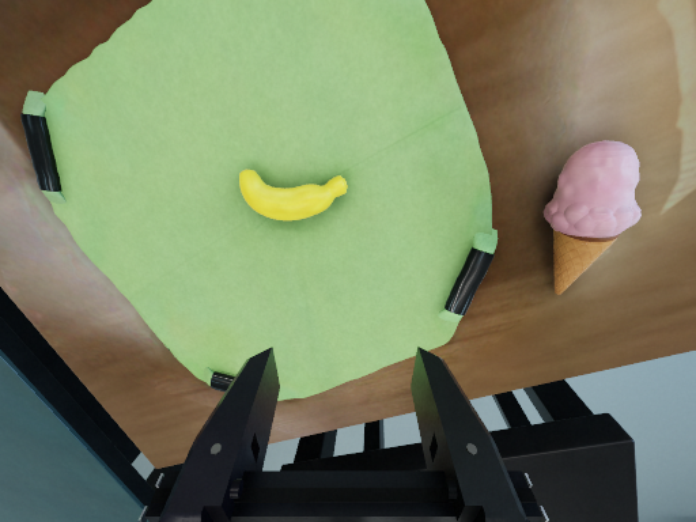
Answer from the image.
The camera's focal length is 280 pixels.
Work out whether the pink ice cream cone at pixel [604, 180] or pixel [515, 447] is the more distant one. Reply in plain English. Seen from the camera, of the pink ice cream cone at pixel [604, 180] and pixel [515, 447] the further one is pixel [515, 447].
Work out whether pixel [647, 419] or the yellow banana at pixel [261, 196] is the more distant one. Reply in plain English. Seen from the camera, of pixel [647, 419] and the yellow banana at pixel [261, 196] the further one is pixel [647, 419].
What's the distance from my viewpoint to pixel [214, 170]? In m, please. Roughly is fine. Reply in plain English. The distance between the lens and pixel [214, 170] is 0.20 meters.
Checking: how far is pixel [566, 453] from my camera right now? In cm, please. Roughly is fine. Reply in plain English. Pixel [566, 453] is at a depth of 24 centimeters.
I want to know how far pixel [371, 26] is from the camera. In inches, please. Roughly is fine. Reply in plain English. From the lens, pixel [371, 26] is about 6 inches away.
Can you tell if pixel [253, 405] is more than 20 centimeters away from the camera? nope
